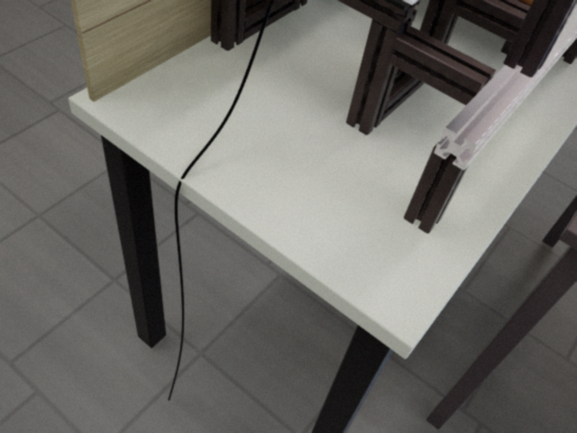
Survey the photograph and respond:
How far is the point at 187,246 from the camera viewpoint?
5.199 feet

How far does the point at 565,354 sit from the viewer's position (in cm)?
151.0

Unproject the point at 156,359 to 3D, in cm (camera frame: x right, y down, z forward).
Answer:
(-31.2, 33.8, 137.3)

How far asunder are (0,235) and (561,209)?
165.2 centimetres

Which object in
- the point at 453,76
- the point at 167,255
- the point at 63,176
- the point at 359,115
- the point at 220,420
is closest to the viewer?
the point at 453,76

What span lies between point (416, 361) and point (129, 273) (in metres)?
0.739

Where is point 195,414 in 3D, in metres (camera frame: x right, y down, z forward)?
(-0.209, 0.444, 1.303)

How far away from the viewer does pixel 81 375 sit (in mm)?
1328

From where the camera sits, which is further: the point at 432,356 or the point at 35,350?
the point at 432,356

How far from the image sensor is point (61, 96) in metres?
1.896

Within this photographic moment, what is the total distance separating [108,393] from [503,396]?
0.936m

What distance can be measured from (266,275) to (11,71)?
1.147 meters

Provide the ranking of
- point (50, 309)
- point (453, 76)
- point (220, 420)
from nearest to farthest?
point (453, 76) < point (220, 420) < point (50, 309)

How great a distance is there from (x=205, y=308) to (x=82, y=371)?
12.62 inches

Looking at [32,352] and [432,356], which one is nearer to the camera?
[32,352]

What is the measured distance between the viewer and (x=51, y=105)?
73.40 inches

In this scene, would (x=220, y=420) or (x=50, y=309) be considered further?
(x=50, y=309)

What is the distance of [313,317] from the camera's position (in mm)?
1493

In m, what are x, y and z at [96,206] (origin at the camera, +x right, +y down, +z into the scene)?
(-0.539, -0.029, 1.635)

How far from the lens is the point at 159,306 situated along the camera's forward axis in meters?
1.287

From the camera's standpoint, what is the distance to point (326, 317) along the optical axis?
149.6 centimetres

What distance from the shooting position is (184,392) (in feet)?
4.367

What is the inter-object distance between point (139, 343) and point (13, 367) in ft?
0.915
